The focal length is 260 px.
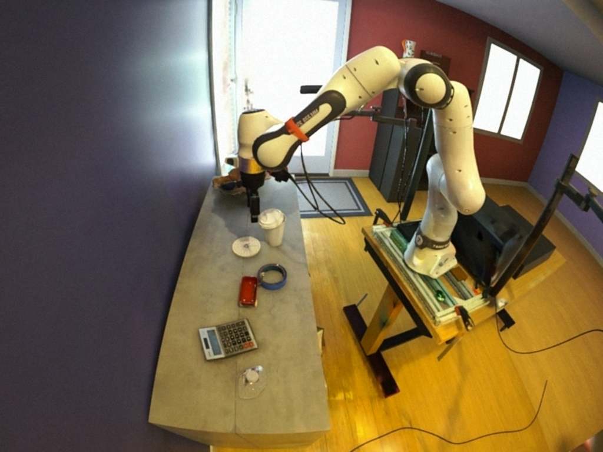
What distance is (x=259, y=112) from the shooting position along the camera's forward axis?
0.639m

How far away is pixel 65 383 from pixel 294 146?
2.125 feet

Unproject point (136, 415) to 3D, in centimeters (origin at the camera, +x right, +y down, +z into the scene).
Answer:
(-37.8, 43.6, 41.4)

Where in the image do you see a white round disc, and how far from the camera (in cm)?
(245, 248), 93.8 cm

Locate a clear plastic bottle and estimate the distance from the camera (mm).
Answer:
[248, 389], 541 mm

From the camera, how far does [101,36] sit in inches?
12.59

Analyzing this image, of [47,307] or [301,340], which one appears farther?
[301,340]

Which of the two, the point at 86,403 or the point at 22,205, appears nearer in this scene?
the point at 22,205

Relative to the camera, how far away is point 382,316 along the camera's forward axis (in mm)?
1088

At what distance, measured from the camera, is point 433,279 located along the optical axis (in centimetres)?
85.5

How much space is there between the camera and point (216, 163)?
1.658 metres

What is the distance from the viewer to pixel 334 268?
6.273 feet

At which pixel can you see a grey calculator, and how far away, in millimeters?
[214,337], 644 millimeters

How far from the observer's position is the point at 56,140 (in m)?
0.271

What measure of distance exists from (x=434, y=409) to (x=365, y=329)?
25.21 inches

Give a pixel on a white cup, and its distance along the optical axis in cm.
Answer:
(274, 236), 93.1 cm

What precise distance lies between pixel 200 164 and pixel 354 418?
1.516 meters

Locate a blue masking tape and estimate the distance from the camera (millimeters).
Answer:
(275, 266), 864 millimeters

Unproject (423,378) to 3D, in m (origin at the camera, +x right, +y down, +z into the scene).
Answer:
(0.706, 0.882, 1.240)

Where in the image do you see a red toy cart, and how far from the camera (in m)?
(247,299), 0.747 m

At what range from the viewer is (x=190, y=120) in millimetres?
1031

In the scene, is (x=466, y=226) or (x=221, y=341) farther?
(x=466, y=226)

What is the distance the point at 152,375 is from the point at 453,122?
1010mm
